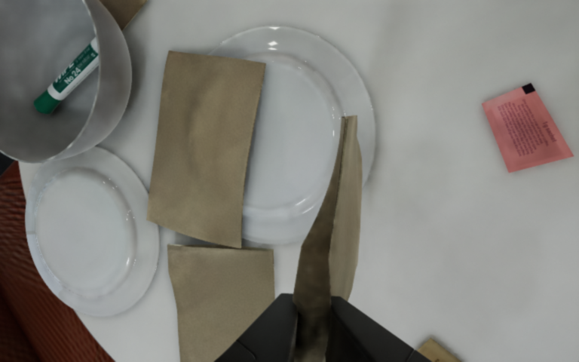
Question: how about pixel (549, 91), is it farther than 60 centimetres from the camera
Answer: no

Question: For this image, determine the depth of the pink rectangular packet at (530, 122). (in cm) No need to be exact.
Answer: It's 26 centimetres away.

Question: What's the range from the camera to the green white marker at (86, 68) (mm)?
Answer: Around 363 millimetres.

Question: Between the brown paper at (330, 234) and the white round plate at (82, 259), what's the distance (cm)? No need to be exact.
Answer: ~39 centimetres

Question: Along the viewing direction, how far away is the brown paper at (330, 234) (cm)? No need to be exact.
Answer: 10 centimetres or so.

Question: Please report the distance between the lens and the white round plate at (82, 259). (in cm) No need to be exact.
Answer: 40 centimetres, roughly.

